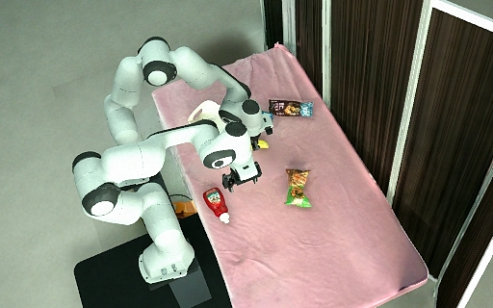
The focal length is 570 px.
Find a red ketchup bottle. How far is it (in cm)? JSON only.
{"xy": [215, 194], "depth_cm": 241.9}
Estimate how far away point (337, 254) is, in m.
2.24
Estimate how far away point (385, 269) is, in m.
2.18
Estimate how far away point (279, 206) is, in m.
2.40
